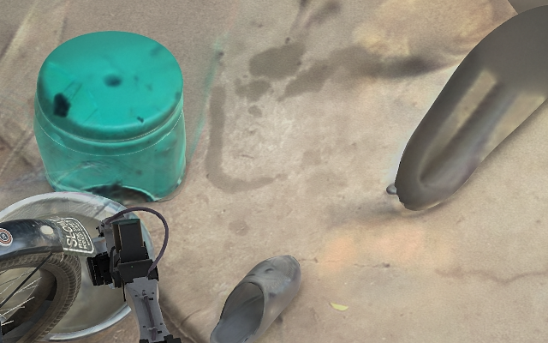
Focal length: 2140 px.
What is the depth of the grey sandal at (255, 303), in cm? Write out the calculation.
Actual span ≈ 10.9 cm
Edge pixels: (236, 286), (274, 319)
Span in pixels = √((274 - 236)² + (319 - 286)²) = 50 px
Distance from the camera = focal length · actual span / span in pixels = 2140 · 10.9 / 50 = 466.5 cm
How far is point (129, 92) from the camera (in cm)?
447.1
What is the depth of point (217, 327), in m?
4.38
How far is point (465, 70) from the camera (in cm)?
480.2
